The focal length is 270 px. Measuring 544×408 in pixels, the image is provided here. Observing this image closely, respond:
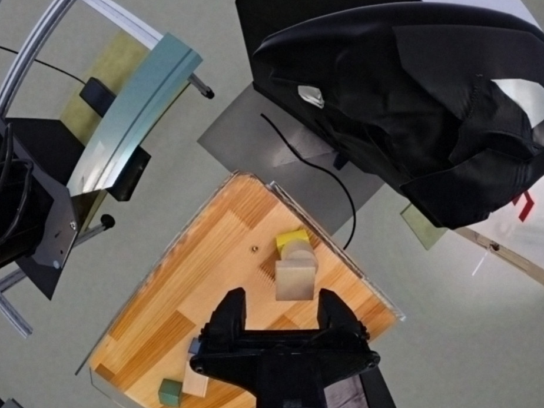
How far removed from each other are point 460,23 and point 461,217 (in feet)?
0.83

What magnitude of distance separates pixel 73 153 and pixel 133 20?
1.479ft

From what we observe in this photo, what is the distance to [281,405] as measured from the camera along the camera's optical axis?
86 mm

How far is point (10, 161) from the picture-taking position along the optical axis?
13.8cm

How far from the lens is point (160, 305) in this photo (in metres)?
0.28

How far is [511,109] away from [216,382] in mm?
536

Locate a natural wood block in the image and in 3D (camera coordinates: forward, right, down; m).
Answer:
(301, 278), at (0.196, 0.022, 0.055)

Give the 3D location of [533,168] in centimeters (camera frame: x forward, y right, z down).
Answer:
(24.6, 35.5, -6.2)

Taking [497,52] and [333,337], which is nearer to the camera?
[333,337]

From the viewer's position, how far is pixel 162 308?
28.3 cm

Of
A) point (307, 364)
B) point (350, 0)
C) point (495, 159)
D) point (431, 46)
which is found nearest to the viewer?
point (307, 364)

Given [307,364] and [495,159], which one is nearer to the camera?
[307,364]

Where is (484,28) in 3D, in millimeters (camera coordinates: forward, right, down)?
(214, 259, -227)

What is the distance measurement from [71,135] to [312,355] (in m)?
0.77

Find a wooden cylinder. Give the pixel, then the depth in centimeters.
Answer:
[304,250], 20.8 centimeters

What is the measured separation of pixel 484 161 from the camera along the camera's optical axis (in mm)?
237

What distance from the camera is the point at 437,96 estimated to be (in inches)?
8.90

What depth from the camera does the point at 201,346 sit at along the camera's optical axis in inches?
5.08

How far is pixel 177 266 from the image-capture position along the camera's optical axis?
0.27 meters
